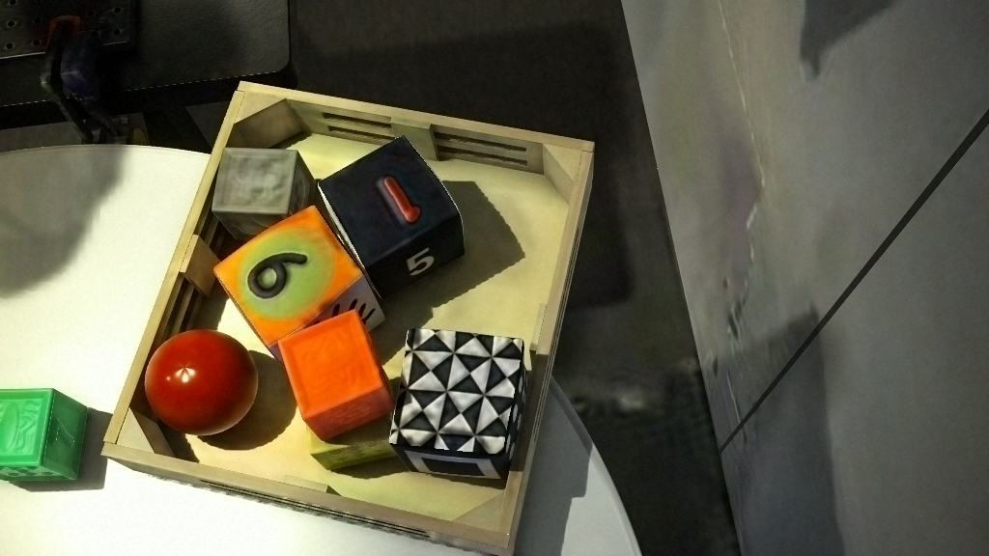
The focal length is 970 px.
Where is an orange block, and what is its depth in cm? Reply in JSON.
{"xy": [353, 376], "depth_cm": 59.9}
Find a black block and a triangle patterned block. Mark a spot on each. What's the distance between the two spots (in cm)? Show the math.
Black block: pixel (403, 196), depth ≈ 67.0 cm
Triangle patterned block: pixel (456, 375), depth ≈ 62.0 cm
Difference across the image ≈ 12.5 cm
Depth difference = 67.0 - 62.0 = 5.0 cm
Distance = sqrt(difference across the image^2 + depth difference^2) = sqrt(12.5^2 + 5.0^2) = 13.5 cm
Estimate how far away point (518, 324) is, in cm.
71.6
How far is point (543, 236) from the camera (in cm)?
74.2
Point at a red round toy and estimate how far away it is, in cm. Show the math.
Location: (179, 393)
Edge pixels: (144, 382), (257, 382)
Apparent size = 257 - 144 = 113 px
Physical size ≈ 7.4 cm
Depth = focal length * physical size / apparent size = 970 * 7.4 / 113 = 63.5 cm
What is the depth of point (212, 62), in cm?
90.9
